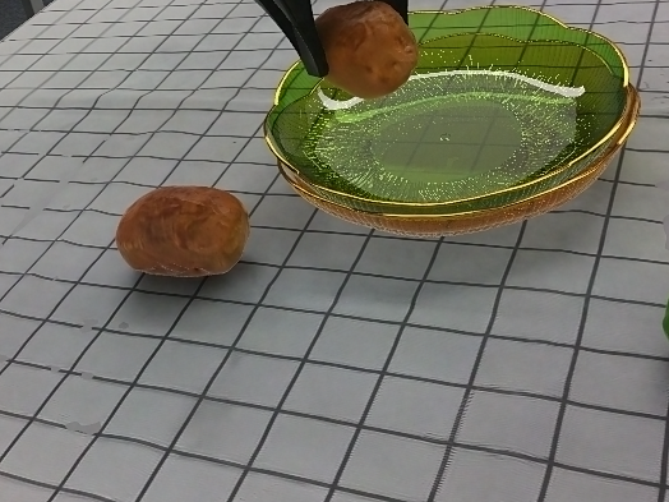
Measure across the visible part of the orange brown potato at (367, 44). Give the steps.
True size ~ 6.7 cm
Opposite edges: (360, 0), (376, 99)
Size in the image = sqrt((376 - 360)**2 + (99 - 0)**2) = 100 px
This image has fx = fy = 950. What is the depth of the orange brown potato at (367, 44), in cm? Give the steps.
Distance from the camera = focal length * true size / size in the image = 950 * 6.7 / 100 = 63.6 cm
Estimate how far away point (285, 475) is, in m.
0.476
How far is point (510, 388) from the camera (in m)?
0.488
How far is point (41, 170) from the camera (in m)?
0.826
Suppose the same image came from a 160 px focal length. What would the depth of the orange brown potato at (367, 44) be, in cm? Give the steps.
Distance from the camera = focal length * true size / size in the image = 160 * 6.7 / 100 = 10.7 cm
